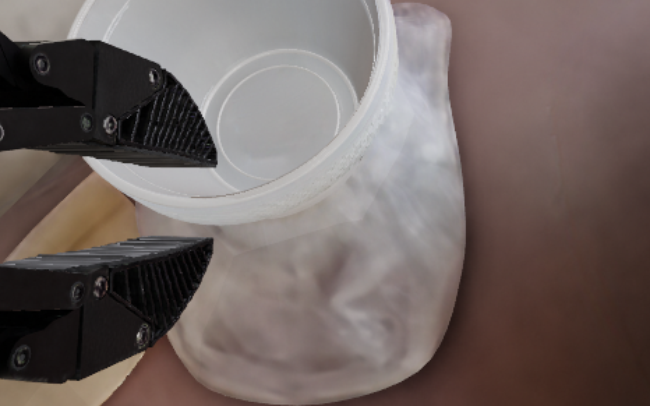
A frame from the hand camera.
Question: whats closer to the camera the spot at (523, 356) or the spot at (180, 148)
A: the spot at (180, 148)
B: the spot at (523, 356)
Answer: A

Question: Identify whichever of the spot at (84, 366) and the spot at (567, 3) lies farther from the camera.
A: the spot at (84, 366)
B: the spot at (567, 3)
Answer: B

Question: Need depth of the spot at (301, 211) from the camera.
A: 10.7 inches
B: 7.1 inches
Answer: A

Question: The spot at (84, 366) from the spot at (301, 211), distance?
A: 2.2 inches
B: 3.6 inches
C: 6.1 inches
D: 1.3 inches
Answer: C

Question: Where along the depth axis is the spot at (262, 396), counting from the camera?
A: 21.4 inches
B: 11.0 inches
Answer: B

Question: Is distance camera to the spot at (204, 233) smaller than 6 inches?
A: Yes
B: No
Answer: B

Question: So how far is the spot at (204, 233) from the spot at (180, 148)?
A: 5.0 inches
B: 7.2 inches
Answer: A

